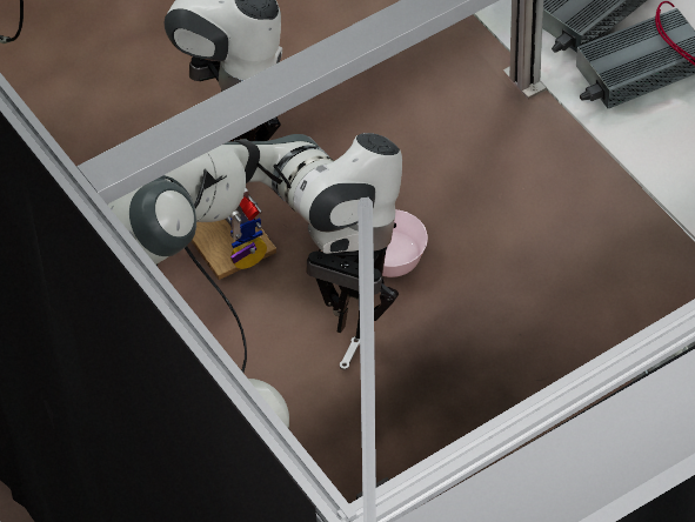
Q1. Point 441,301 — depth? [centimetres] Roughly is fine. Just the number.
A1. 444

Q2. depth from camera for point 519,147
[centimetres] Roughly is fine. Just the number.
A2. 464

Q3. What's the range from the camera to point 387,325? [centimetres] Roughly is fine. Just the number.
A3. 441

Q4. How far is point 419,433 from me, looking through this camera? [centimetres] Roughly is fine. Just the number.
A4. 428

Q5. What's the depth to point 206,481? [centimetres] Roughly is fine. Just the number.
A5. 311

